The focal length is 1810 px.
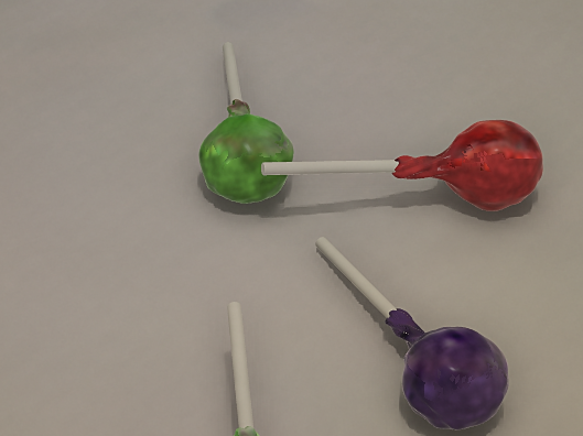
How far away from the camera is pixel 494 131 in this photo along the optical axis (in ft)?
1.706

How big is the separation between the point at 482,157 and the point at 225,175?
7.3 centimetres

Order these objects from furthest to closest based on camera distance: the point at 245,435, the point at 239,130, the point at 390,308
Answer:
the point at 239,130, the point at 390,308, the point at 245,435

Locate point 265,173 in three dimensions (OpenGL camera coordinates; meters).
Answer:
(-0.007, 0.012, -0.505)

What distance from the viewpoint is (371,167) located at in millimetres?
515

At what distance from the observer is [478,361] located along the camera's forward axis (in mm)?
452

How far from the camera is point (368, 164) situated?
515 mm

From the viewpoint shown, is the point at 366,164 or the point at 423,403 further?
the point at 366,164

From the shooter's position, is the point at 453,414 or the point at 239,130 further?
the point at 239,130

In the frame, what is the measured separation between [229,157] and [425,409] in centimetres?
10.1

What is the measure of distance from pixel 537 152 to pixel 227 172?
89 millimetres

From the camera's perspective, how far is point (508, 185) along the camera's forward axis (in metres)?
0.518

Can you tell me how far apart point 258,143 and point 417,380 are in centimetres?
9.5

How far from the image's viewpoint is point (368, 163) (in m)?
0.515

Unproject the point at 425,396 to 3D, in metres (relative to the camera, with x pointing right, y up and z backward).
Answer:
(0.034, -0.045, -0.453)

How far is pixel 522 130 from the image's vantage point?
20.58 inches

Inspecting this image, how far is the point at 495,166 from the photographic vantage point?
0.516 metres

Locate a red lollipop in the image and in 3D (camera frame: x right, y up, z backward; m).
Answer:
(492,176), at (0.057, 0.012, -0.517)
